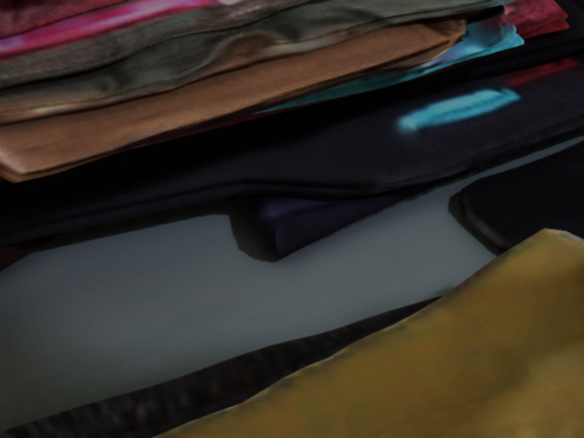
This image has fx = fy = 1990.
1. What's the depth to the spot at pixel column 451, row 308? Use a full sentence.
Looking through the camera, the spot at pixel column 451, row 308 is about 70.3 centimeters away.
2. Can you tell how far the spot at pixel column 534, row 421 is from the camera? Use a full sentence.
The scene depth at the spot at pixel column 534, row 421 is 65.4 centimeters.
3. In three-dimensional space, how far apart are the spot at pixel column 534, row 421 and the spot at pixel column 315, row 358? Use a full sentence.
From the spot at pixel column 534, row 421 to the spot at pixel column 315, row 358 it is 8.8 centimeters.
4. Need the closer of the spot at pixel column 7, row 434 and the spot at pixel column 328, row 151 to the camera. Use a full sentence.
Between the spot at pixel column 7, row 434 and the spot at pixel column 328, row 151, the one more in the foreground is the spot at pixel column 7, row 434.
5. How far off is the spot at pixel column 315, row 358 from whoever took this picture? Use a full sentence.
Along the camera's viewing axis, the spot at pixel column 315, row 358 is 70.2 centimeters out.
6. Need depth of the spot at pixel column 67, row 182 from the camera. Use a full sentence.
The spot at pixel column 67, row 182 lies at roughly 76.9 centimeters from the camera.
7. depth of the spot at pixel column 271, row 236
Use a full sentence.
The spot at pixel column 271, row 236 sits 76.8 centimeters from the camera.
